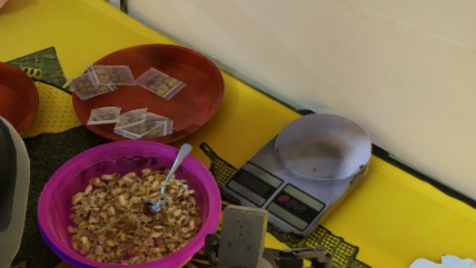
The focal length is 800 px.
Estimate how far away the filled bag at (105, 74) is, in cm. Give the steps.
Actual size ≈ 7.6 cm
Edge pixels: (87, 74), (132, 75)
Size in pixels = √((132 − 87)² + (75 − 74)²) = 45 px
Distance = focal length × actual size ÷ size in pixels = 800 × 7.6 ÷ 45 = 135.1 cm
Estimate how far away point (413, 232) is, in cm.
116.1
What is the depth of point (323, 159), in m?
1.223
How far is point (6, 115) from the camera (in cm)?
133.7
